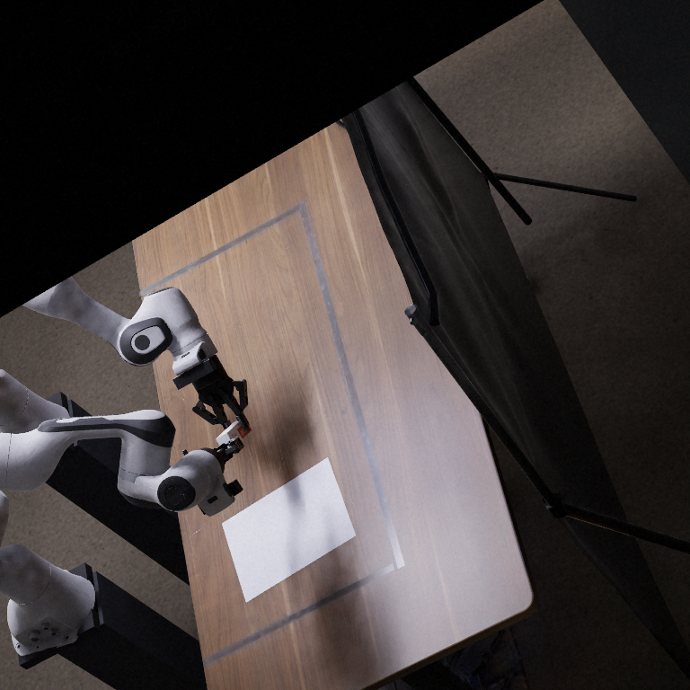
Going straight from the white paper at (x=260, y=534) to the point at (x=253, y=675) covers 0.32 m.
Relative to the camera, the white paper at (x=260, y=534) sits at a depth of 4.36 m.
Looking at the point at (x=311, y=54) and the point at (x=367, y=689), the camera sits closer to the point at (x=311, y=54).
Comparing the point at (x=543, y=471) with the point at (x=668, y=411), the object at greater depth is the point at (x=668, y=411).
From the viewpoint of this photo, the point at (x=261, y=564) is 4.32 m away.
